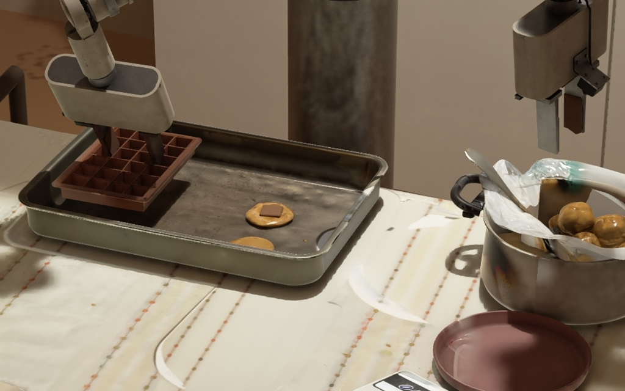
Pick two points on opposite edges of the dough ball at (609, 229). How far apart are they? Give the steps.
Physical size ≈ 3.8 cm
Endpoints: (609, 214), (609, 244)
Size in the image = 244 - 214 = 30 px
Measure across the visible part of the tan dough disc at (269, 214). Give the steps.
Physical size ≈ 6.3 cm
Endpoints: (245, 214), (293, 214)
Size in the image = 293 - 245 = 48 px
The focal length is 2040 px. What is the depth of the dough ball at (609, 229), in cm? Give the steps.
Depth = focal length * physical size / size in the image = 2040 * 3.8 / 30 = 258.4 cm
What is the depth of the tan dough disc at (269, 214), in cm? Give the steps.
Depth = focal length * physical size / size in the image = 2040 * 6.3 / 48 = 267.8 cm
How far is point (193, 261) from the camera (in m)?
2.54
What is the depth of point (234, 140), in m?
2.77
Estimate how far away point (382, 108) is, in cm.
291.9
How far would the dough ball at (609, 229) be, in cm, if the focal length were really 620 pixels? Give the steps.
Depth = focal length * physical size / size in the image = 620 * 3.8 / 30 = 78.5 cm
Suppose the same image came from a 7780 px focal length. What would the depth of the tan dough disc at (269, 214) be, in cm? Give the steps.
Depth = focal length * physical size / size in the image = 7780 * 6.3 / 48 = 1021.1 cm
